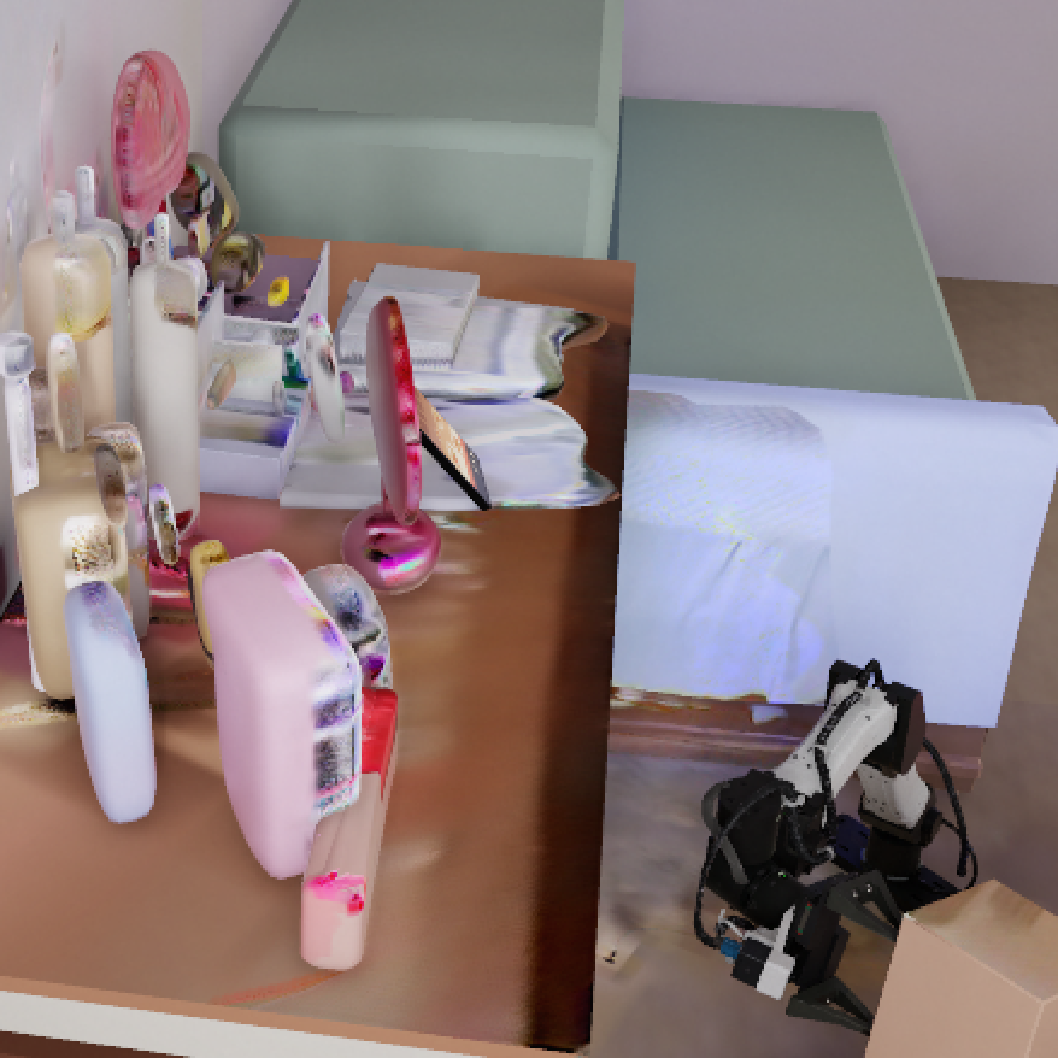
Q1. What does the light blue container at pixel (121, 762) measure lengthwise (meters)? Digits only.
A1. 0.18

